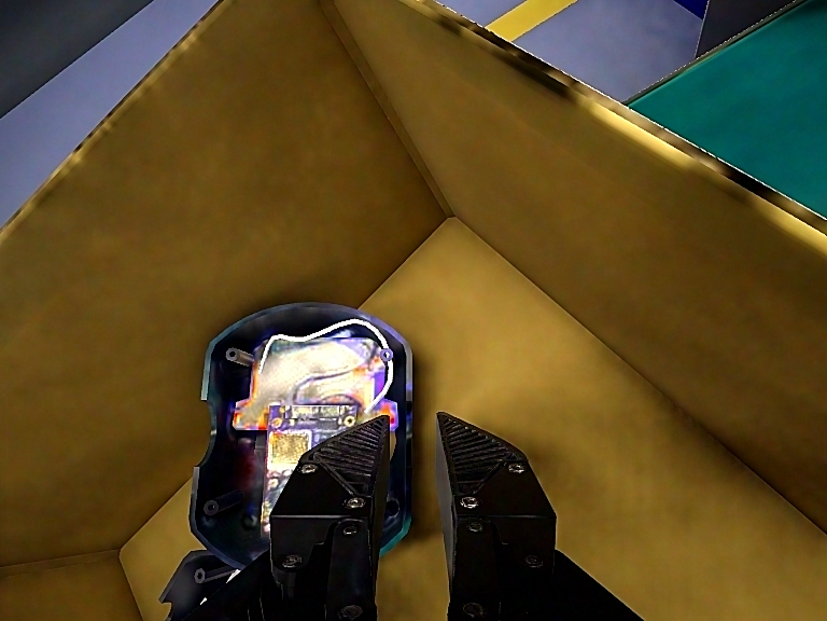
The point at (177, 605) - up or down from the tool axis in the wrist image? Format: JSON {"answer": "down"}
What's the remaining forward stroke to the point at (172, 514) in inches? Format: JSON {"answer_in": 3.0}
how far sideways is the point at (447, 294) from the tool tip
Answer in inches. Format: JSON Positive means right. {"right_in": 0.7}
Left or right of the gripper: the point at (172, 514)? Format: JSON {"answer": "left"}
